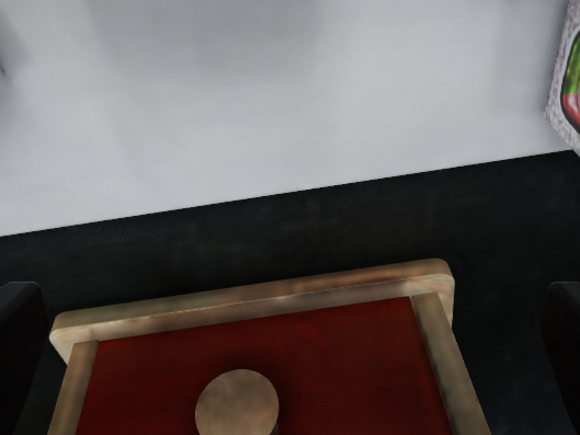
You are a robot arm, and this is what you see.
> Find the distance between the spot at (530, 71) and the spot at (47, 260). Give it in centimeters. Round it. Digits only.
16
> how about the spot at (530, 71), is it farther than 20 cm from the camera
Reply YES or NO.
NO
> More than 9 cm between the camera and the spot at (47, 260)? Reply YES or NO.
YES
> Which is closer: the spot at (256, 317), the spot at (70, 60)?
spot at (70, 60)
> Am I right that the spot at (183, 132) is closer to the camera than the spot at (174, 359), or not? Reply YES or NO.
YES
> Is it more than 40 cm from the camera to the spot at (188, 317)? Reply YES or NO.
NO
